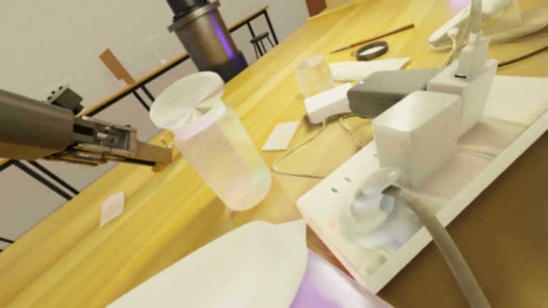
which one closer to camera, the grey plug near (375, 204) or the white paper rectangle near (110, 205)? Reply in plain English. Comparing how far the grey plug near (375, 204) and the white paper rectangle near (110, 205) are from the camera, the nearer is the grey plug.
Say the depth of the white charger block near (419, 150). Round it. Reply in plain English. The scene depth at the white charger block near (419, 150) is 0.11m.
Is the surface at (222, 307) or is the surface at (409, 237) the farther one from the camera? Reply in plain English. Of the surface at (222, 307) and the surface at (409, 237), the more distant from the viewpoint is the surface at (409, 237).
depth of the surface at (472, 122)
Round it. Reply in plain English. The distance between the lens and the surface at (472, 122) is 0.14m.
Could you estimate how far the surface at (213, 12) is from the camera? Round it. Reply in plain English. The distance from the camera to the surface at (213, 12) comes out to 0.65m.
